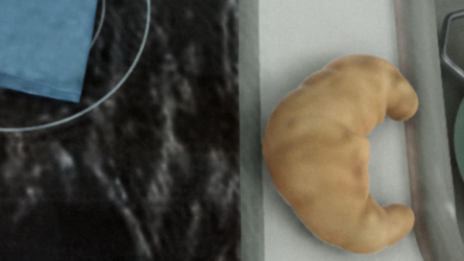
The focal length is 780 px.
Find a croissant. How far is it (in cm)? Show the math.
Position in the image: (323, 105)
Opposite edges: (336, 246), (342, 56)
Size in pixels = √((342 − 336)² + (246 − 56)²) = 190 px
Physical size ≈ 6.1 cm
Distance from the camera = focal length × physical size / size in pixels = 780 × 6.1 / 190 = 25.0 cm
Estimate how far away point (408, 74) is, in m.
0.262
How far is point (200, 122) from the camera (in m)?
0.245
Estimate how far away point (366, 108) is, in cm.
23.9
